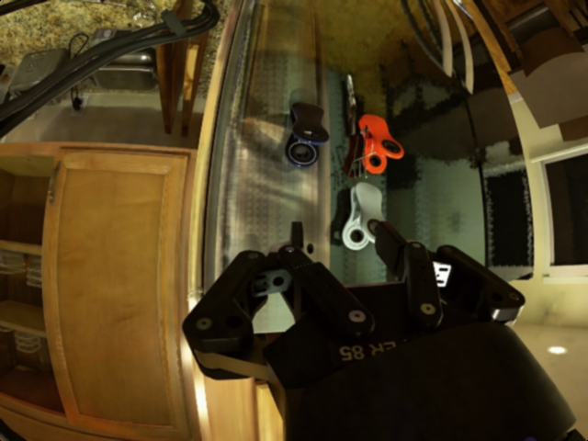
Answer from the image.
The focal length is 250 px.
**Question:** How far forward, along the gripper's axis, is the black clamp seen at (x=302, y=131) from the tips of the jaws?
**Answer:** Around 0.064 m forward.

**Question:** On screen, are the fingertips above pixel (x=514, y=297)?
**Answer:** Yes.

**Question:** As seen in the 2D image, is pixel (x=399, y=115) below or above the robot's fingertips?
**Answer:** Pixel (x=399, y=115) appears above the robot's fingertips in the 2D image.

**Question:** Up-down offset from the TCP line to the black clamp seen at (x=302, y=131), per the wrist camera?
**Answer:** The black clamp seen at (x=302, y=131) is 0.065 m up.

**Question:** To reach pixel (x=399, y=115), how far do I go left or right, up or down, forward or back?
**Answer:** Approximately 0.116 m right, 0.093 m up and 0.181 m forward.

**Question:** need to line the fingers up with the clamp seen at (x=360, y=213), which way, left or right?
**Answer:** Right, as far as I can tell.

